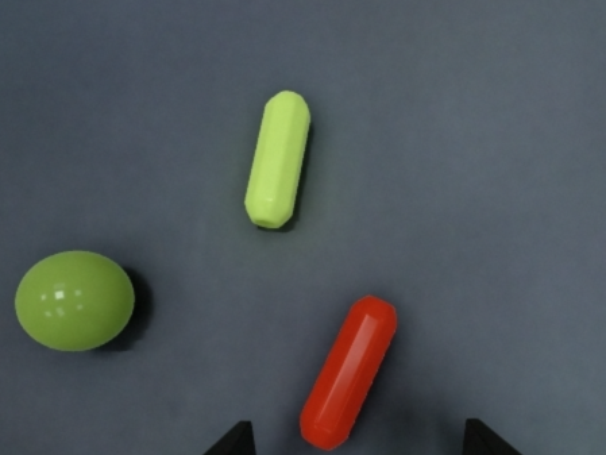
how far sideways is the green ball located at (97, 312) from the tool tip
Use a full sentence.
The TCP must translate sideways to align with the green ball located at (97, 312), by 8.5 cm left.
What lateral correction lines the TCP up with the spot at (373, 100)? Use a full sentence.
The off-center distance of the spot at (373, 100) from the gripper centerline is 0.8 cm right.
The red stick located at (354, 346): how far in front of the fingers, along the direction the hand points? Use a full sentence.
Only counting the approach direction, the red stick located at (354, 346) is forward of the fingertip plane by 4.0 cm.
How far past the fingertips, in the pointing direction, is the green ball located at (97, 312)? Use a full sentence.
The fingertips would come level with the green ball located at (97, 312) after a forward move of 3.9 cm.
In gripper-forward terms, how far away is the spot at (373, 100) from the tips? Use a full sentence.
Counting only the direction the gripper points, the spot at (373, 100) is ahead of the jaw tips by 11.6 cm.
